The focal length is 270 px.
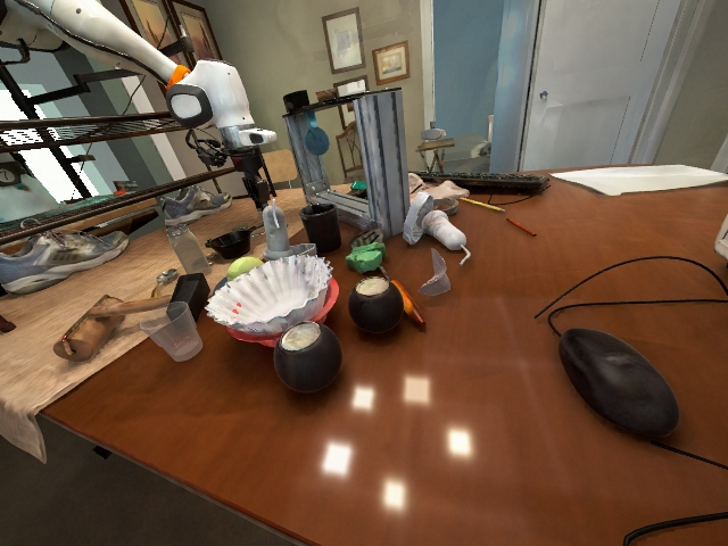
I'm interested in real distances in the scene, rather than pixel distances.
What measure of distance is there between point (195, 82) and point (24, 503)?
1568mm

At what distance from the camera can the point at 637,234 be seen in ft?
1.420

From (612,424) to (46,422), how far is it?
2.082 m

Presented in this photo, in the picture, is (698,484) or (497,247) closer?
(698,484)

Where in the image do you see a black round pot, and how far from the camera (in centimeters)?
(390,307), 30.5 centimeters

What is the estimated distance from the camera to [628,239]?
0.425m

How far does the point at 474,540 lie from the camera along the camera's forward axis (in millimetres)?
165

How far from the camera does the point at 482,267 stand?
1.379 feet

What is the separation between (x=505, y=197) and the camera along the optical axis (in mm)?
678

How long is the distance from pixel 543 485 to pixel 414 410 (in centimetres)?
9.9

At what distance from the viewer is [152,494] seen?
0.922m

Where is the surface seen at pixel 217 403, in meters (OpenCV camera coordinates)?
(-0.154, 0.137, 0.280)

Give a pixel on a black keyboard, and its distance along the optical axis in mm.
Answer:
[536, 181], 654 mm

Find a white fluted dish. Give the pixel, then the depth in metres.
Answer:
(273,308), 0.379 metres

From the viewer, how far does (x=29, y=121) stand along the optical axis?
492 millimetres

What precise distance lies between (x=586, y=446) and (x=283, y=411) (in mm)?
251

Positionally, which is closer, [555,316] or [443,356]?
[443,356]

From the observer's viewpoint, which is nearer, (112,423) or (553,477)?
(553,477)

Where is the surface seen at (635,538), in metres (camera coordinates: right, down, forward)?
(0.156, 0.153, 0.154)

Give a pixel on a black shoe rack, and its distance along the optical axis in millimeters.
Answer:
(42, 123), 507 millimeters

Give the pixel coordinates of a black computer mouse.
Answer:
[625, 395]

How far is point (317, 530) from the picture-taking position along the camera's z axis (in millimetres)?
180

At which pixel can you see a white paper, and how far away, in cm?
[628,175], 66.3 cm
